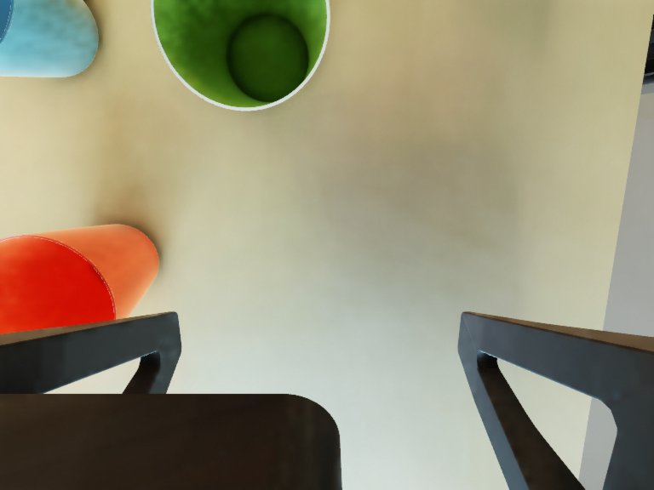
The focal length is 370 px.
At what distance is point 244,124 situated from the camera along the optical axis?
0.256 m

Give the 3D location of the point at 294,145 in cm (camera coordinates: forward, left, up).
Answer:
(26.0, 2.3, 7.0)

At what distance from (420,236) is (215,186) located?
15.4 cm

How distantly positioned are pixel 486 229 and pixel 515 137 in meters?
0.067

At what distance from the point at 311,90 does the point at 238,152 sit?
0.065 metres

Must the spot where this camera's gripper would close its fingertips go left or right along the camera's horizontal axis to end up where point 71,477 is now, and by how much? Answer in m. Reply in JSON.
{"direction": "left", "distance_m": 0.019}

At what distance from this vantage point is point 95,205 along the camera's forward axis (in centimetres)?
26.9

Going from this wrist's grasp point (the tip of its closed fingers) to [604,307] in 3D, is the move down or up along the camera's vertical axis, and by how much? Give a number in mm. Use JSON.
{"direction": "down", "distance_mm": 22}

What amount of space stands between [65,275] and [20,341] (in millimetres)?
239

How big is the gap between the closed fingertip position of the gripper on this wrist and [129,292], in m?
0.149

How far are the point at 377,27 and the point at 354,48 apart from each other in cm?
1.9

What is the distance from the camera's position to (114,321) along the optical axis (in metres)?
0.088

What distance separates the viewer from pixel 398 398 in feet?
1.032

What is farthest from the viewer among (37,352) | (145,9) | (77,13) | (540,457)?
(145,9)

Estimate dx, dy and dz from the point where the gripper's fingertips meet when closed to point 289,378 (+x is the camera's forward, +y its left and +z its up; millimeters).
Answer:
(188, 28, -83)

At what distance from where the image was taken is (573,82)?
0.825 feet

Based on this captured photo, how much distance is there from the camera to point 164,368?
10.8 cm

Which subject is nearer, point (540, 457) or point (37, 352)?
point (37, 352)

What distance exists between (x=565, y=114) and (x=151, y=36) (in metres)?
0.282

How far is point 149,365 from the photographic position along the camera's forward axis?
10.5cm

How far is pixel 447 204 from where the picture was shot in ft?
0.892

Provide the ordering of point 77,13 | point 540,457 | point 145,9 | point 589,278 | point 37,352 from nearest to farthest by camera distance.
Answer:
point 37,352 → point 540,457 → point 77,13 → point 145,9 → point 589,278

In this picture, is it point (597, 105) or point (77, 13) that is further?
point (597, 105)

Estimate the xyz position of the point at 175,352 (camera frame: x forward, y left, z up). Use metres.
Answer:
(0.116, 0.047, -0.033)

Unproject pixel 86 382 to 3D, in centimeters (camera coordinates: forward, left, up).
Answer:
(30.7, 19.8, -11.3)

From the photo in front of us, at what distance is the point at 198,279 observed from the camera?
0.934 ft

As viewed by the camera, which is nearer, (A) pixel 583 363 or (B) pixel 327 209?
(A) pixel 583 363
